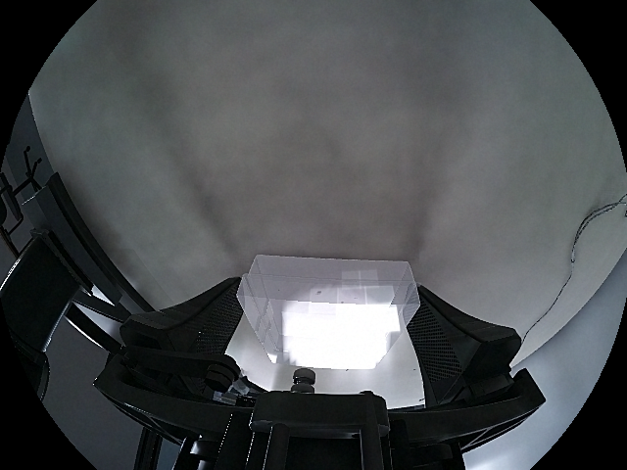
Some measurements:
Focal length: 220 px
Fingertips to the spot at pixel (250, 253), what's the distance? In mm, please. 49 millimeters away.
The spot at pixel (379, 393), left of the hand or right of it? I'd say right.
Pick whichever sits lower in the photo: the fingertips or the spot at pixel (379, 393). In the photo, the spot at pixel (379, 393) appears lower than the fingertips.
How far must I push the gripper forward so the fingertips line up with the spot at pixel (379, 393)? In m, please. Around 0.153 meters forward.
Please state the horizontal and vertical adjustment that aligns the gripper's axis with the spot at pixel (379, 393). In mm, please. Move 134 millimeters right and 391 millimeters down.
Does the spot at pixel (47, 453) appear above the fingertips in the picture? No.
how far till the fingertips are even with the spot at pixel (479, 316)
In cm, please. Roughly 2.9 centimeters.
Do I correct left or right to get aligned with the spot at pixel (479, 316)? Easy: right.
